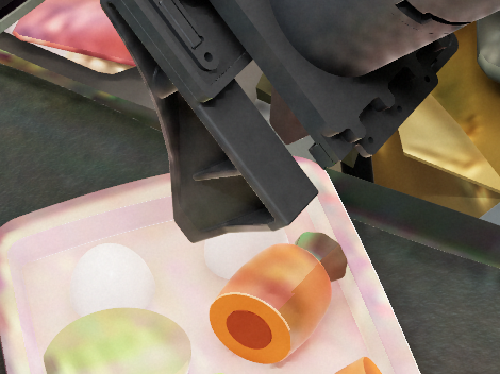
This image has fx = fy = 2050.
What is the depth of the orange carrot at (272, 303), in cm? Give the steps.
True span ≈ 6.0 cm
Opposite edges: (234, 352), (327, 235)
Span in the image = √((327 - 234)² + (352 - 235)²) = 149 px
Distance from the camera = focal length × true span / span in the image = 2050 × 6.0 / 149 = 82.6 cm
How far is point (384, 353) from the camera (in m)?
0.791
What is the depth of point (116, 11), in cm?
68.6
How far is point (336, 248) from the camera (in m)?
0.820
